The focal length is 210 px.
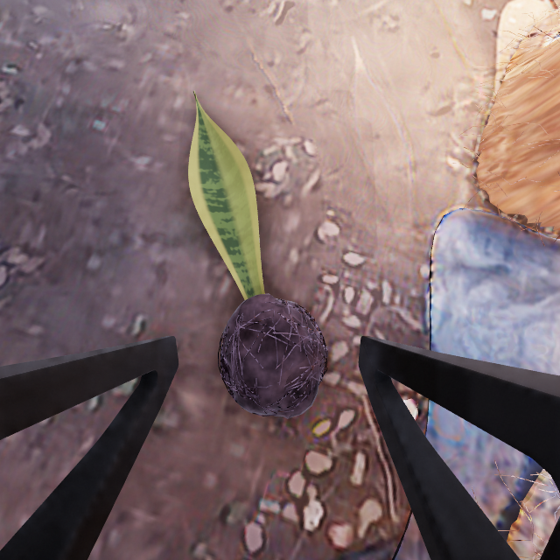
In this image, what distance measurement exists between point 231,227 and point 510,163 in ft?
0.536

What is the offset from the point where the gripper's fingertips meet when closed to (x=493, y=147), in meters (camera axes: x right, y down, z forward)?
(0.133, -0.109, 0.038)

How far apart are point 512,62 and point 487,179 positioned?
0.093m

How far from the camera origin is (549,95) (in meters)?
0.112

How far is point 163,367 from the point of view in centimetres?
7.7

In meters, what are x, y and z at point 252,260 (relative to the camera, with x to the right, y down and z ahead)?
(-0.014, -0.010, 0.107)

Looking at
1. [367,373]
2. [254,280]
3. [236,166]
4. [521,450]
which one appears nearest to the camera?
[521,450]

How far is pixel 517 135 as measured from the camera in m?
0.121

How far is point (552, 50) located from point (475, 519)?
0.230m

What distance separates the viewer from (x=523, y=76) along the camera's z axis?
0.129m

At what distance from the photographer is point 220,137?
13.2 centimetres

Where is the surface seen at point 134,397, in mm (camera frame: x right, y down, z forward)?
(-48, 39, 69)

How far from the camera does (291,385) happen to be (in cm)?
7.9

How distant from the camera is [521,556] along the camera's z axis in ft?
0.302

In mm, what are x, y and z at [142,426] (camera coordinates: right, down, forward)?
(-43, 46, 66)

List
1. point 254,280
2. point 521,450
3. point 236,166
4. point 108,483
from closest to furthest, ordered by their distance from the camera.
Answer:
point 521,450
point 108,483
point 254,280
point 236,166

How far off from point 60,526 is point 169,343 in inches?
1.82

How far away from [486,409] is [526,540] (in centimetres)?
13.3

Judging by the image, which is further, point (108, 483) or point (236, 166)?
point (236, 166)

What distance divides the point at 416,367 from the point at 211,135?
162 mm

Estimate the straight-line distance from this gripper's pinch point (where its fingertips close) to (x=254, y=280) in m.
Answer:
0.034

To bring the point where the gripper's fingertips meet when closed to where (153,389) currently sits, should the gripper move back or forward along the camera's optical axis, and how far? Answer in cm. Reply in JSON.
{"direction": "back", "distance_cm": 1.7}

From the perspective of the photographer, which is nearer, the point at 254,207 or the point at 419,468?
the point at 419,468

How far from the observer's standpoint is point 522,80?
0.128m

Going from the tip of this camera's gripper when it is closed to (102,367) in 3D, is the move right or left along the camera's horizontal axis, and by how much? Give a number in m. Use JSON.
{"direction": "left", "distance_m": 0.039}

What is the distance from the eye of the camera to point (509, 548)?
1.74 inches

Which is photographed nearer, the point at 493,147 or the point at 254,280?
the point at 254,280
